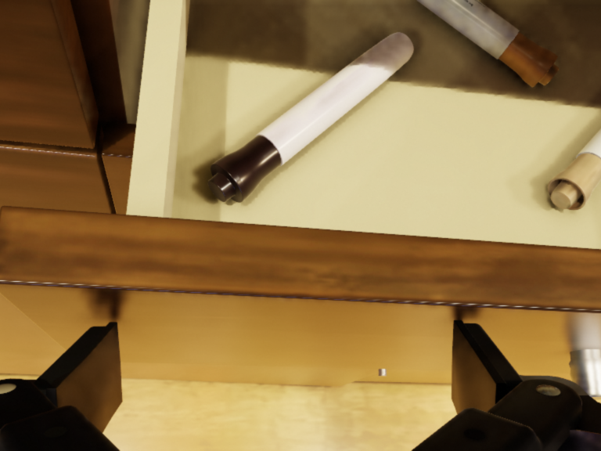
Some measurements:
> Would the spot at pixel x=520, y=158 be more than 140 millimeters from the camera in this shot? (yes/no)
Yes.
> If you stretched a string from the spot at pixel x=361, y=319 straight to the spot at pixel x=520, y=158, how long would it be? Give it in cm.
17.2
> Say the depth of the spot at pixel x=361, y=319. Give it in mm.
154
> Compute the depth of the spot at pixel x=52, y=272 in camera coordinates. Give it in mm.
124
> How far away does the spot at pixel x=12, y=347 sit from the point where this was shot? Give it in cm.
76.6
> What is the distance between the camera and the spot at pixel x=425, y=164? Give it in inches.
11.0
